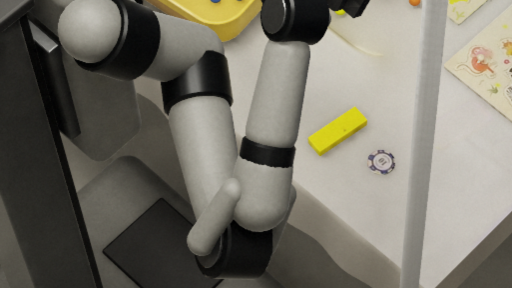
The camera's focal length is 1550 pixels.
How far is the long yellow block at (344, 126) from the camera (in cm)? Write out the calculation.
True size ≈ 9.0 cm
Edges: (312, 148), (362, 114)
Size in pixels = sqrt((362 - 312)^2 + (148 - 114)^2) = 60 px
Depth = focal length * true size / size in pixels = 1550 * 9.0 / 60 = 232.5 cm
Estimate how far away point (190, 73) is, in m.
1.927
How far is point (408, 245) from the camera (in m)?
1.690
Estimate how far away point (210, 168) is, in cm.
187.2
